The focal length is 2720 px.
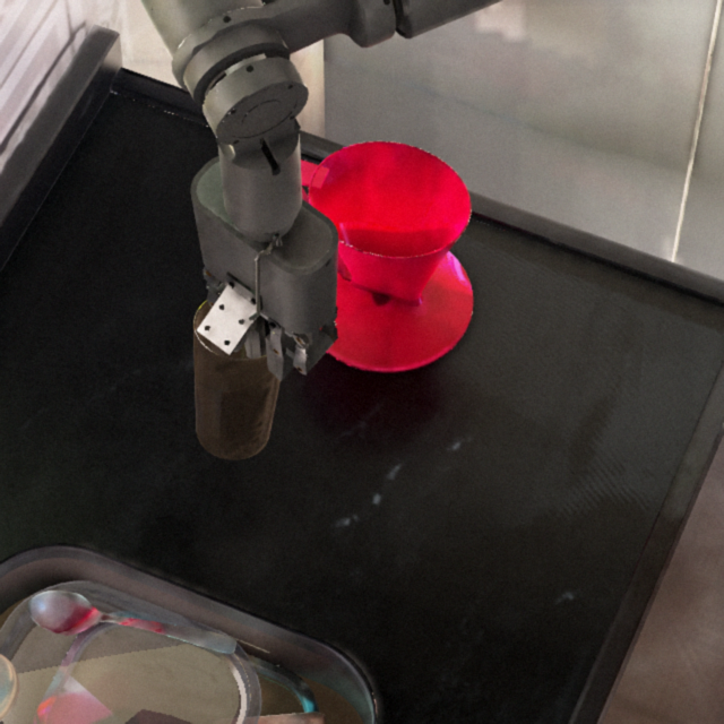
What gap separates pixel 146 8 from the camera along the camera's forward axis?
1527 millimetres

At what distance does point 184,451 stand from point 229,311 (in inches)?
11.23

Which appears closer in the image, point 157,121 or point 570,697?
point 570,697

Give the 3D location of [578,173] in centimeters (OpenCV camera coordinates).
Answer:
(20.8, -18.1, 261.6)

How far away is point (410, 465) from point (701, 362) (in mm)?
234

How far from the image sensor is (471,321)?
79.87 inches

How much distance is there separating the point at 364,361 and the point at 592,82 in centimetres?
59.0

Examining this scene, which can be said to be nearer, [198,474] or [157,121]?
[198,474]

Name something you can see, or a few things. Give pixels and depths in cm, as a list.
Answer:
- spoon [68, 605]: 194.3 cm

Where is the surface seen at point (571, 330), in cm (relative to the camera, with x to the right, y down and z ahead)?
(15.6, -2.3, 202.6)

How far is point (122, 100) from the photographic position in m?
2.137

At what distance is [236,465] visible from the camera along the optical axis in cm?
196.0

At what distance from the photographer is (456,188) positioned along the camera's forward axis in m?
1.945

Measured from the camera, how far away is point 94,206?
208.2cm

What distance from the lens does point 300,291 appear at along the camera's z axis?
5.381 ft

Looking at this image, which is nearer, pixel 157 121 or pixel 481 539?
pixel 481 539

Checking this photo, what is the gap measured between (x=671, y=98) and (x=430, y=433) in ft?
2.031

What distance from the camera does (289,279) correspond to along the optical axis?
1.628 m
